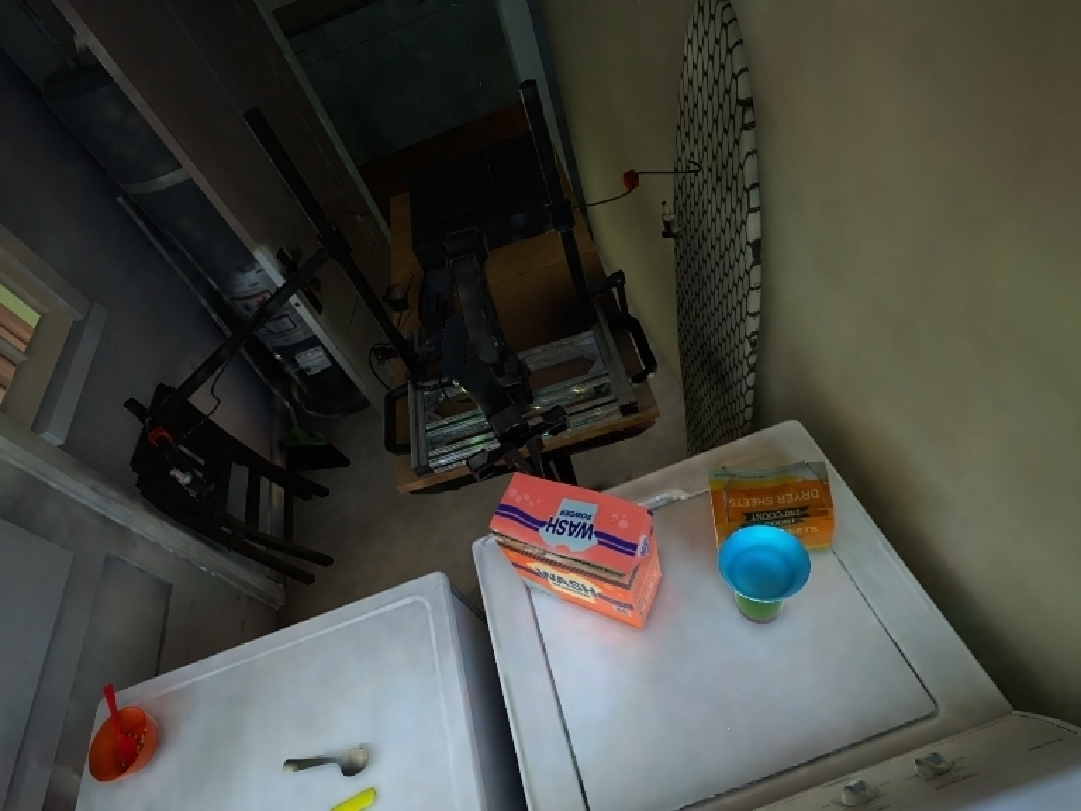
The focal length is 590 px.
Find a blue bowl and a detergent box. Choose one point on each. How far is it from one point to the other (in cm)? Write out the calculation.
Blue bowl: at (756, 577), depth: about 88.2 cm
Detergent box: at (534, 523), depth: about 90.0 cm
Offset in the image plane: about 34.1 cm
Depth offset = 90.0 - 88.2 = 1.8 cm
Total distance = sqrt(offset in the image plane^2 + depth offset^2) = sqrt(34.1^2 + 1.8^2) = 34.1 cm
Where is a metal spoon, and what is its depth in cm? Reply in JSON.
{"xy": [352, 758], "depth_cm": 97.8}
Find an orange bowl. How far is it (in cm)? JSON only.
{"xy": [107, 742], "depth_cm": 108.3}
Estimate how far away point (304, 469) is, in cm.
257.2
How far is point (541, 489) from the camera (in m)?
0.920
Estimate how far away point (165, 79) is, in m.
1.533
